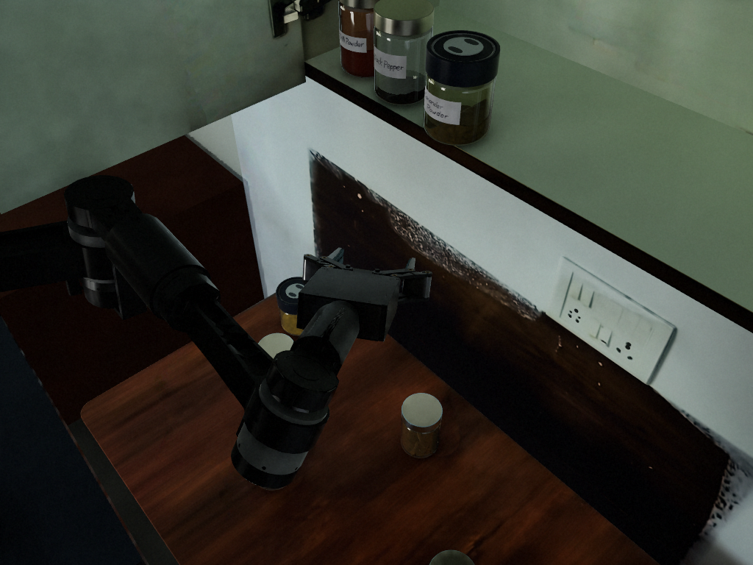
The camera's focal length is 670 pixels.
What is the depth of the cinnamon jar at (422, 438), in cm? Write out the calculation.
Real span ≈ 7.2 cm
Edges: (400, 437), (438, 440)
Apparent span = sqrt((438 - 400)^2 + (440 - 437)^2) = 38 px
Depth = focal length * real span / apparent span = 670 * 7.2 / 38 = 126.9 cm
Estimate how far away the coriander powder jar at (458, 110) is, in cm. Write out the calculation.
Real span ≈ 8.0 cm
Edges: (424, 108), (491, 112)
Apparent span = sqrt((491 - 424)^2 + (112 - 108)^2) = 67 px
Depth = focal length * real span / apparent span = 670 * 8.0 / 67 = 80.0 cm
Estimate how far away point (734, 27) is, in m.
0.773
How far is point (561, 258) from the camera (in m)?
1.188
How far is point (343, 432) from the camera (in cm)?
133.6
